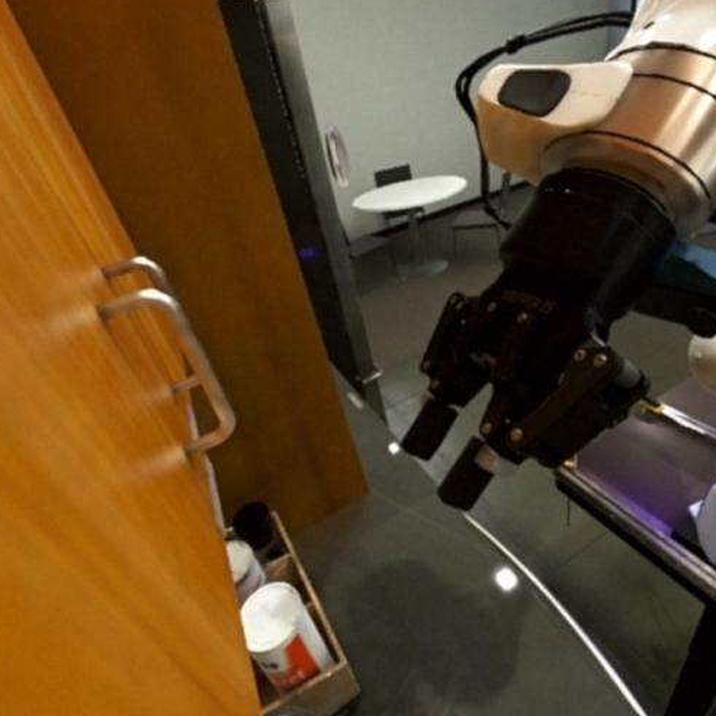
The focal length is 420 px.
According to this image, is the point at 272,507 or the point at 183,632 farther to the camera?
the point at 272,507

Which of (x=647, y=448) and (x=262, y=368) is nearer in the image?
(x=262, y=368)

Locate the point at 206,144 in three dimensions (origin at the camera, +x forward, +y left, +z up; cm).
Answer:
(50.1, 17.4, 25.2)

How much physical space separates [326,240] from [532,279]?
109.3cm

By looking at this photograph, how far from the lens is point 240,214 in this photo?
1.793 feet

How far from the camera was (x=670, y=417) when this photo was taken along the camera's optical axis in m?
0.821

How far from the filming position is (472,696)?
0.539m

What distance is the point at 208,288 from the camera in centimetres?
56.9

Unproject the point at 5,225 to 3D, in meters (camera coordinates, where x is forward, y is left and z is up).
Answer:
(0.146, 0.116, 0.044)

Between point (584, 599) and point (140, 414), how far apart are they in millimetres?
1632

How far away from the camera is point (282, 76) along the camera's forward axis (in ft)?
3.405

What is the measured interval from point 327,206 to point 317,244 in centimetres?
11.1

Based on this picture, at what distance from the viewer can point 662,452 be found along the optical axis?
2.578ft

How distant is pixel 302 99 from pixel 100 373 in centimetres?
112.2

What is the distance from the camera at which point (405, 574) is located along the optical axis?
2.286 ft

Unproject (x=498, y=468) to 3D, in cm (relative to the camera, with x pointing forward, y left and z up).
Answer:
(19.5, -6.8, -5.2)

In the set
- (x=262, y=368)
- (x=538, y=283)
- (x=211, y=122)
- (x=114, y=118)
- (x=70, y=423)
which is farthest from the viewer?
(x=262, y=368)

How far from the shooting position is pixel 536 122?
0.641ft

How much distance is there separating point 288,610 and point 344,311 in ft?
3.209

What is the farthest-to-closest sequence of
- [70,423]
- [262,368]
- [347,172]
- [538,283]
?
[347,172], [262,368], [538,283], [70,423]

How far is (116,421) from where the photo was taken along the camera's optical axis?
0.167 metres

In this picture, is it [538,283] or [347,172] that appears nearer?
[538,283]

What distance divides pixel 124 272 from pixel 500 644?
0.649 m
